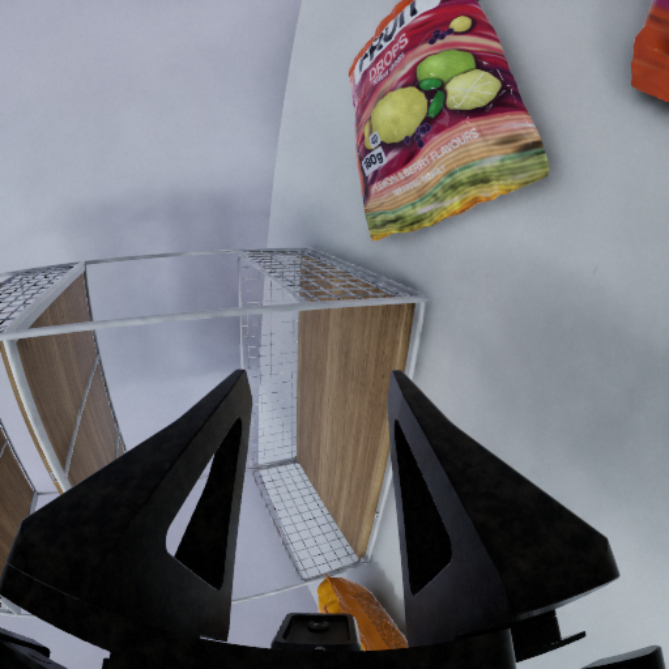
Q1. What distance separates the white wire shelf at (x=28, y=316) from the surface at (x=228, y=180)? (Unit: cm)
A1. ~38.9 centimetres

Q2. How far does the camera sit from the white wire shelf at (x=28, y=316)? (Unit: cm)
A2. ~14.1 centimetres

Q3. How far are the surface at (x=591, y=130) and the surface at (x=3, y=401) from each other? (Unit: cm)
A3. ~87.4 centimetres

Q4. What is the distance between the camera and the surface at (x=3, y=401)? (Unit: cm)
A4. ~45.5 centimetres

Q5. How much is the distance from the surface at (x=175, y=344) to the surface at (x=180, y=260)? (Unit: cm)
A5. ~16.2 centimetres

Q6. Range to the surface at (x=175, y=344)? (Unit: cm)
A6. ~58.0 centimetres

